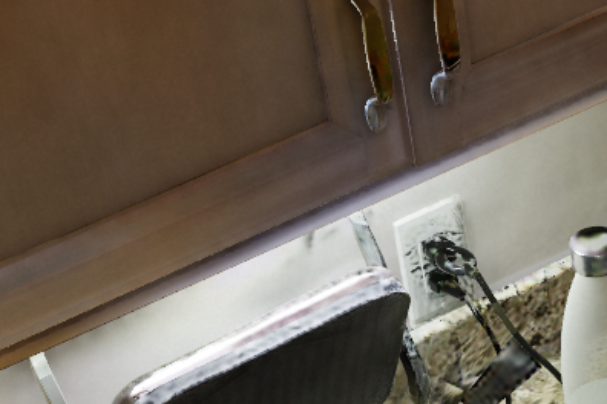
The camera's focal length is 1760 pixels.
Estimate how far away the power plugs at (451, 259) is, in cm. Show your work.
Real size ≈ 5.7 cm
Edge pixels: (449, 238), (456, 298)
Size in pixels = √((456 - 449)² + (298 - 238)²) = 60 px
Distance from the camera = focal length × real size / size in pixels = 1760 × 5.7 / 60 = 167.2 cm
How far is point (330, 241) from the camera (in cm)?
164.7
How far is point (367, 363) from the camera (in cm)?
156.4
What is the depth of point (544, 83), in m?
1.246
